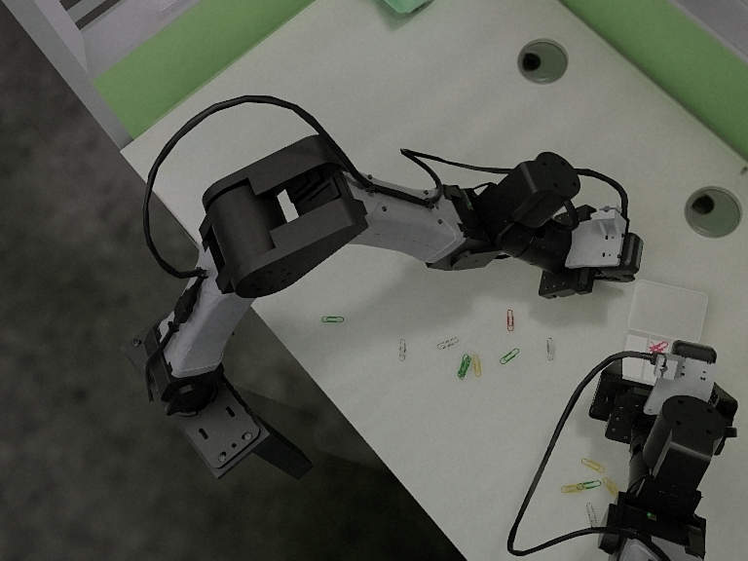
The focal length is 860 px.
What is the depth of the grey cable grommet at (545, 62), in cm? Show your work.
Real size: about 6.4 cm
Edges: (518, 62), (566, 62)
Size in the image = 566 - 518 = 48 px
Depth = focal length * real size / size in the image = 860 * 6.4 / 48 = 114.7 cm
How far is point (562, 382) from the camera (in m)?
1.01
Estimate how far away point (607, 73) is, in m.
1.14
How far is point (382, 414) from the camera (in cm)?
102.1
